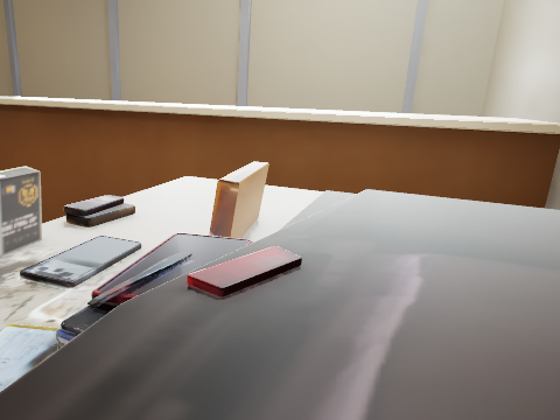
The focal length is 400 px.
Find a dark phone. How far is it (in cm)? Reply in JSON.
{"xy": [100, 201], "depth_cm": 68.9}
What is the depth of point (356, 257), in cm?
23.4
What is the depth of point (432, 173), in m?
1.13
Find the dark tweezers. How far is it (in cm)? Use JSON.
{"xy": [153, 272], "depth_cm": 34.3}
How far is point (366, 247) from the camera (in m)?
0.25
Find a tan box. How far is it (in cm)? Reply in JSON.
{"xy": [237, 219], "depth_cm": 54.9}
